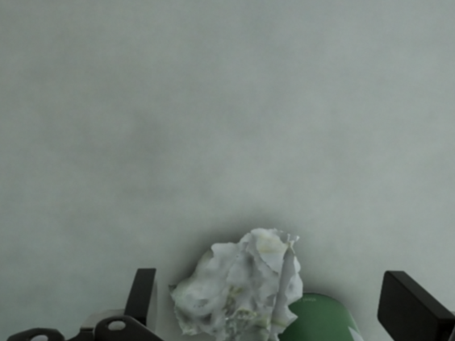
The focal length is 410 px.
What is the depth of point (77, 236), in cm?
21.7
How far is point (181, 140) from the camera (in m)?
0.193
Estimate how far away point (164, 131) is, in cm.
19.0
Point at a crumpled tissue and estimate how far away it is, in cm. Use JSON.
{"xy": [253, 300], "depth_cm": 19.4}
